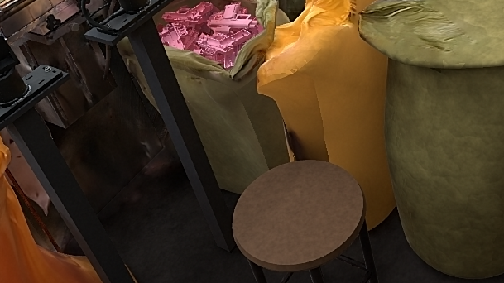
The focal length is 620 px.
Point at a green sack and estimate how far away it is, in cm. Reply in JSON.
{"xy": [463, 127], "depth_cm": 146.1}
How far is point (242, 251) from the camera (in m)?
1.341
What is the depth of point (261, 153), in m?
1.781
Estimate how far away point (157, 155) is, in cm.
233.7
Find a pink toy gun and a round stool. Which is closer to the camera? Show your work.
Pink toy gun: at (228, 21), depth ≈ 179.5 cm
Round stool: at (289, 234), depth ≈ 134.2 cm
Depths: 134.2 < 179.5
Closer: round stool
